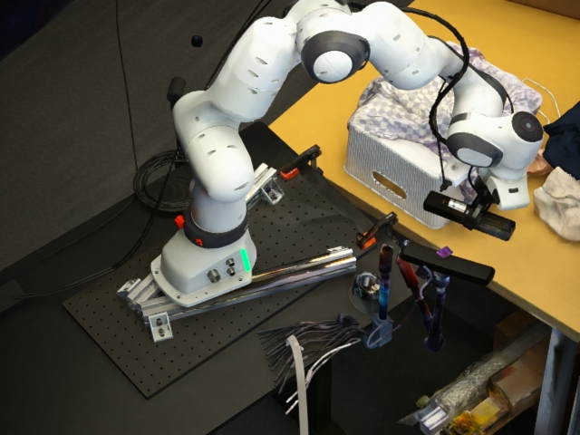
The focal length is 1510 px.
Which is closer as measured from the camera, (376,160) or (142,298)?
(142,298)

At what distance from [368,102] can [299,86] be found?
1.316 metres

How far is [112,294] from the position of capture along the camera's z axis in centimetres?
315.4

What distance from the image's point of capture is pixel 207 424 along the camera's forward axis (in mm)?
2957

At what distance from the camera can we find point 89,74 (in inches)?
188.55

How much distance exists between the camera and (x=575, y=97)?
11.949ft

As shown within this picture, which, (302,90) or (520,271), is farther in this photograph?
(302,90)

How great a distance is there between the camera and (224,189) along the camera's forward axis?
279.9cm

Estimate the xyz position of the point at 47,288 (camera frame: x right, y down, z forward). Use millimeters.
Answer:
(-511, 150, 3183)

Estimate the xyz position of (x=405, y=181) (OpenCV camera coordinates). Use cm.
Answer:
(25.7, -8.0, 335.8)

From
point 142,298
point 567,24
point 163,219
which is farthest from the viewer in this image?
point 567,24

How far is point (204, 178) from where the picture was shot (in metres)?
2.811

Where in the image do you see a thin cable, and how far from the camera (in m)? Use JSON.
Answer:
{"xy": [307, 379], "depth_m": 2.982}

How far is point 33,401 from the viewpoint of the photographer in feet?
9.847

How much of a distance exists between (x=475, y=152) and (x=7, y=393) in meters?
1.043

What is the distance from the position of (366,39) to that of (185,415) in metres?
0.837

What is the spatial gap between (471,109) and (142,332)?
2.652 ft

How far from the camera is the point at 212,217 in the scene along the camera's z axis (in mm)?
2967

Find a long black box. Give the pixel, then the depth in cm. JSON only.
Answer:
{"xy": [432, 204], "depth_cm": 318.7}
